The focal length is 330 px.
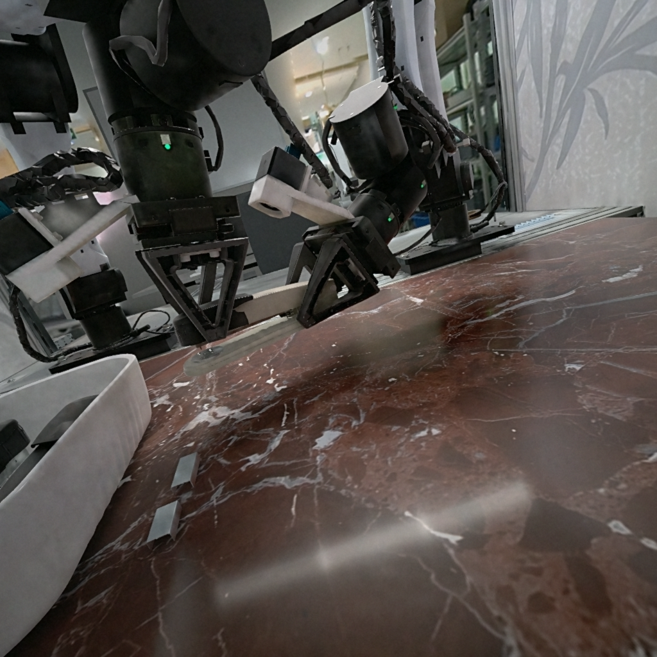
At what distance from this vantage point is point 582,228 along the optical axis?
0.536m

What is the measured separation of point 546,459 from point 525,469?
0.042 feet

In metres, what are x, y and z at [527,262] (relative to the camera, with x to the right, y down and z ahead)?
(0.275, -0.091, 0.453)

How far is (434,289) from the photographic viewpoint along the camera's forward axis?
459 millimetres

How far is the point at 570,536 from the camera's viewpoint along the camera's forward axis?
128 millimetres

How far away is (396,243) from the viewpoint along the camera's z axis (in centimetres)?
92.3

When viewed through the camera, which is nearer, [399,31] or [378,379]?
[378,379]

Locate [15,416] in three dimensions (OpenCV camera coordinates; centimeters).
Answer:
(-29.8, 8.4, 31.3)

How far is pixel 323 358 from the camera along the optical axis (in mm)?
347

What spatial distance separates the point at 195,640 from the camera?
131mm

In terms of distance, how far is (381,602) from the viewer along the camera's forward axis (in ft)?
0.410

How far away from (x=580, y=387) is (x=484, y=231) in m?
0.458

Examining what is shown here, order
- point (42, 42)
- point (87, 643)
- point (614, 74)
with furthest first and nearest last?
point (614, 74) → point (42, 42) → point (87, 643)

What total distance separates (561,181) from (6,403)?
38.47 inches

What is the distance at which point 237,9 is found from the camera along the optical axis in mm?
165

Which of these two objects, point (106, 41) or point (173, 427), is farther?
point (173, 427)

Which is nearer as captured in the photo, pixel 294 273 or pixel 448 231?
pixel 294 273

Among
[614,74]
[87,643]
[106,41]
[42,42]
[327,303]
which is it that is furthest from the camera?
[614,74]

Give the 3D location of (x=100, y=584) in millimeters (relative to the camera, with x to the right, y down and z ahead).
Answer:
(-116, 130, 167)

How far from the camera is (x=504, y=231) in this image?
0.557 m

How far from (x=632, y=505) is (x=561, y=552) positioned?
3.8 centimetres

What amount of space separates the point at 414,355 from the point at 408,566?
0.608ft

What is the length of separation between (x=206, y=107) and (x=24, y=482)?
261 millimetres
